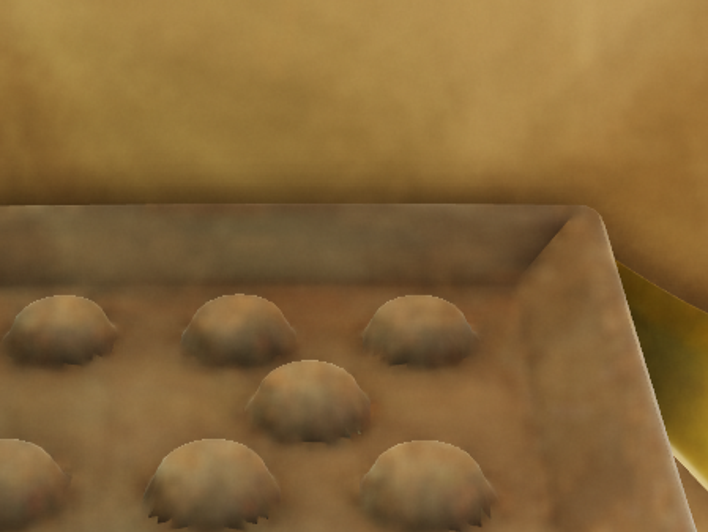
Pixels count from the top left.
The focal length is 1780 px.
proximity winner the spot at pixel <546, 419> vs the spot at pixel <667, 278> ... spot at pixel <546, 419>
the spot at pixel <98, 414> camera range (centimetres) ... 11.5
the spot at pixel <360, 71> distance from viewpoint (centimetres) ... 14.6
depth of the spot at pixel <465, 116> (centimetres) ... 14.7
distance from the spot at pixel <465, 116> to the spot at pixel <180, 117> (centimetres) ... 2.3
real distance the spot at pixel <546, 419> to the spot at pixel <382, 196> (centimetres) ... 4.0
